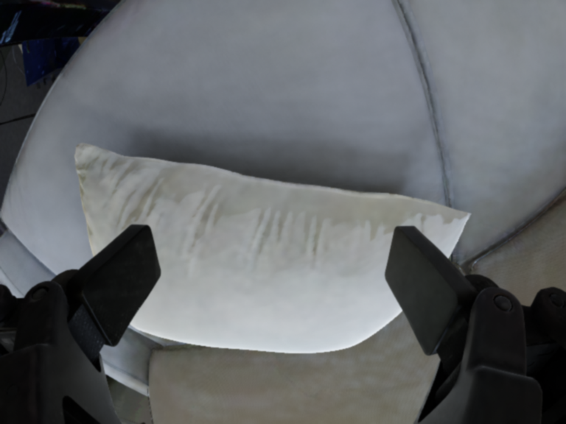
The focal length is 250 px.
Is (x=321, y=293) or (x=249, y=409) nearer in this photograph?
(x=321, y=293)

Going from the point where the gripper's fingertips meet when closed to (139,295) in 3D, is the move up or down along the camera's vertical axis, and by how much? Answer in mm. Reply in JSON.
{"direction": "down", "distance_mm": 18}

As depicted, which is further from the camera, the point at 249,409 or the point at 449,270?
the point at 249,409

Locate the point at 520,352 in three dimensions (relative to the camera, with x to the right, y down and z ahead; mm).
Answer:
(38, 23, 23)

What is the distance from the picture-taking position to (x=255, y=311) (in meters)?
0.204

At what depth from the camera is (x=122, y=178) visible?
182 mm

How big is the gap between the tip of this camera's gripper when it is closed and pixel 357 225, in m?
0.138

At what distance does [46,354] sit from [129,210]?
18.4 centimetres

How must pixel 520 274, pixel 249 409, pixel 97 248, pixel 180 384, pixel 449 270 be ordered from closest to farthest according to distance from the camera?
1. pixel 449 270
2. pixel 97 248
3. pixel 520 274
4. pixel 249 409
5. pixel 180 384

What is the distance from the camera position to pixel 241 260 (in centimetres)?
19.3

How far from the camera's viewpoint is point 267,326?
0.214 m

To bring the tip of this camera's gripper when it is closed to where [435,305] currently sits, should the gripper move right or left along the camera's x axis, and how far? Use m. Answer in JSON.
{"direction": "right", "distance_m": 0.041}

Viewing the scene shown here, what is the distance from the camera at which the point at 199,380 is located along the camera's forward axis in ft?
1.602

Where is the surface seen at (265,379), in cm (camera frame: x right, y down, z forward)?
(-3.6, 34.4, 43.4)

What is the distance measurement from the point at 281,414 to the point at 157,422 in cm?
44.6

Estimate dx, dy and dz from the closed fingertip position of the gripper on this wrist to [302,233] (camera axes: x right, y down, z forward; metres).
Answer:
(0.020, 0.009, 0.111)

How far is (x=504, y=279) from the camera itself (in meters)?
0.328

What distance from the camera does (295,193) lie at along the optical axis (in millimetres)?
225

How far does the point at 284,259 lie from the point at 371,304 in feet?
0.310

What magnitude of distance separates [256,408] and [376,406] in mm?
243

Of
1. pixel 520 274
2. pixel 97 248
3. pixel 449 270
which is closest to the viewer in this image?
pixel 449 270

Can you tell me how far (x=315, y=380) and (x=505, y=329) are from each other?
47.1cm

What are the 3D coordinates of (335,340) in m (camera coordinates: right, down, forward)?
(0.056, 0.136, 0.236)

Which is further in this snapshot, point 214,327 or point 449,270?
point 214,327

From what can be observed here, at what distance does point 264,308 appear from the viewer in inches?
8.04

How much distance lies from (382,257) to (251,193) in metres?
0.127

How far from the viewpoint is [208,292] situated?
0.631 feet
